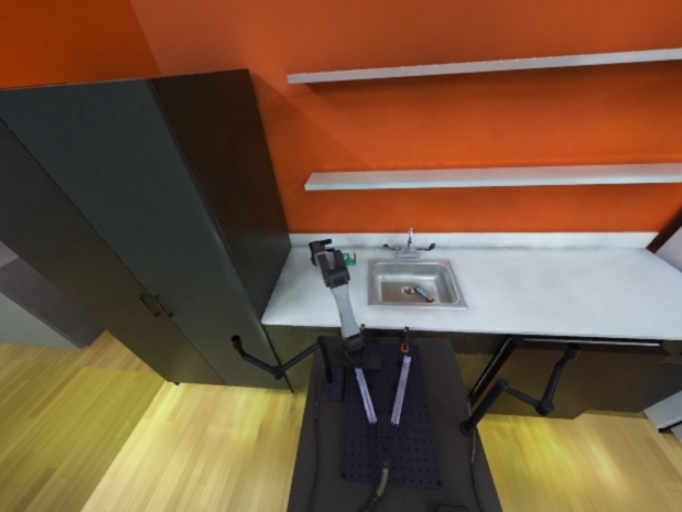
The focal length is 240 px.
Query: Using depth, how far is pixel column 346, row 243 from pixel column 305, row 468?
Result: approximately 113.4 cm
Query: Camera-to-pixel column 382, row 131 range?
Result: approximately 116.5 cm
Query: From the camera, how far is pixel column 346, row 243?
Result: approximately 160.1 cm
